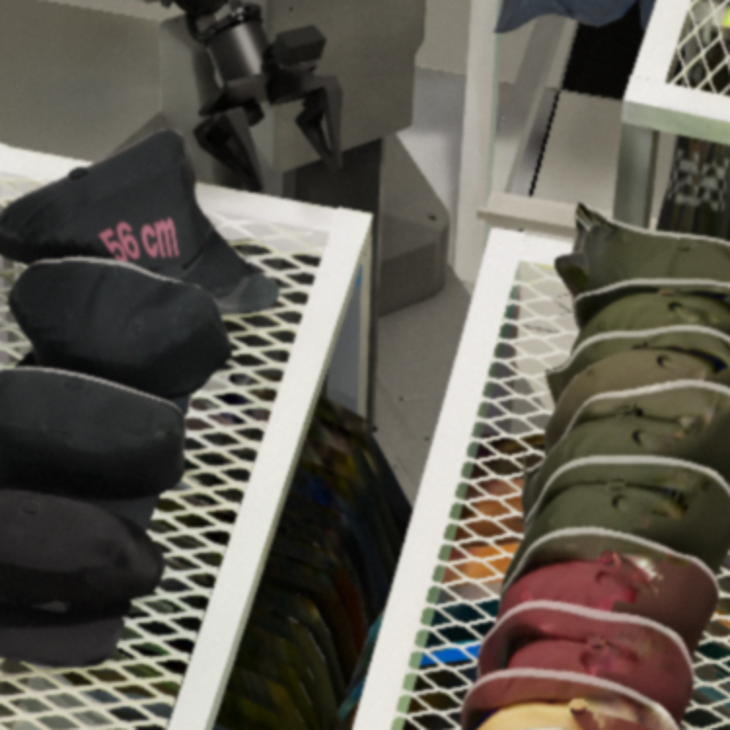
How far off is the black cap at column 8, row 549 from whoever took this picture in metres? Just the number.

4.37

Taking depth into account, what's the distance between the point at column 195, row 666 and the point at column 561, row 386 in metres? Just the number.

0.45

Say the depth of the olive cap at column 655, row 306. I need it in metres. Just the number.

4.57

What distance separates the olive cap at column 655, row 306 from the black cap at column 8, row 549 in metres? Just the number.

0.65

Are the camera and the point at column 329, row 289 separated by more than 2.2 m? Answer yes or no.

yes

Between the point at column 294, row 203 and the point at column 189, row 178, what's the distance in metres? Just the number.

0.11

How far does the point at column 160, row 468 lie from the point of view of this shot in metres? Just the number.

4.52

